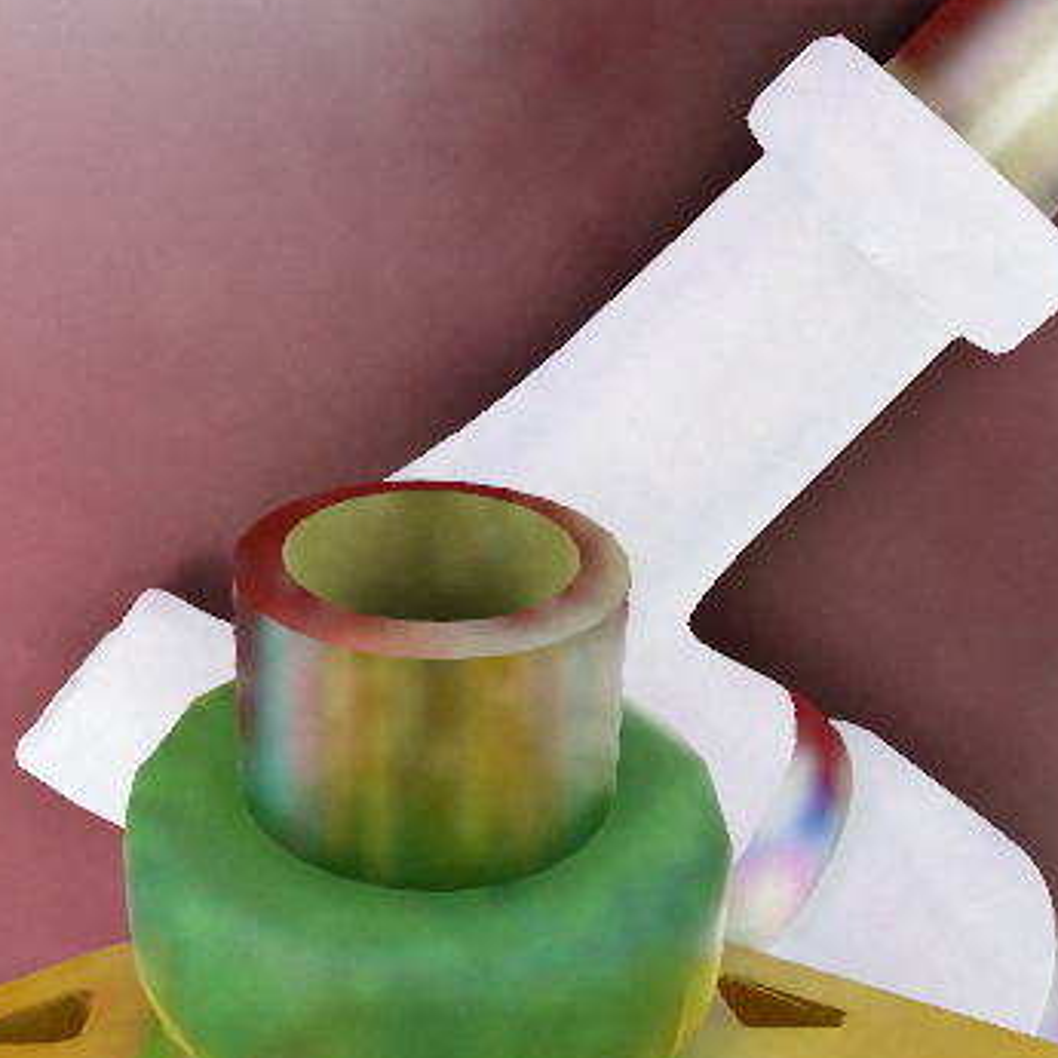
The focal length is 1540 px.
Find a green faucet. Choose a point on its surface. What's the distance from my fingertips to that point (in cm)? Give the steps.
Where the fingertips would meet: at (407, 1013), depth ≈ 9.2 cm
Green faucet: at (412, 789), depth ≈ 6.4 cm
Forward = object depth - fingertip depth = 6.4 - 9.2 = -2.8 cm
Right of the fingertips ≈ -0.1 cm
Down from the fingertips ≈ -2.0 cm
Straight-line distance = √(forward² + right² + down²) = √((-2.8)² + (-0.1)² + (-2.0)²) = 3.4 cm
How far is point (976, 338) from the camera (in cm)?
11.2
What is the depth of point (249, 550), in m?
0.070
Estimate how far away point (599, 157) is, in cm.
13.3
